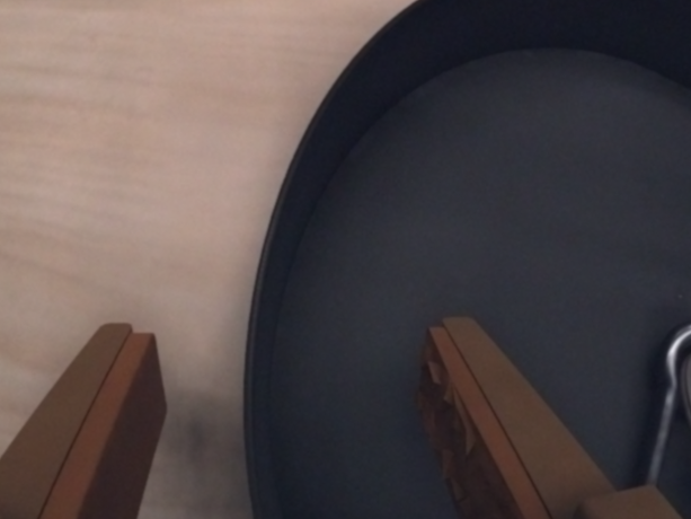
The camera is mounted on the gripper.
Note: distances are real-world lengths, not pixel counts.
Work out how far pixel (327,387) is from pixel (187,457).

0.026 m

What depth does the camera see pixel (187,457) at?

0.077 m

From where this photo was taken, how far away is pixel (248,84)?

0.095 m

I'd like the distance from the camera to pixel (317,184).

0.080 m

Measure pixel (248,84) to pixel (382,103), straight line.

0.027 m

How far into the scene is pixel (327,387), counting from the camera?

0.081 m

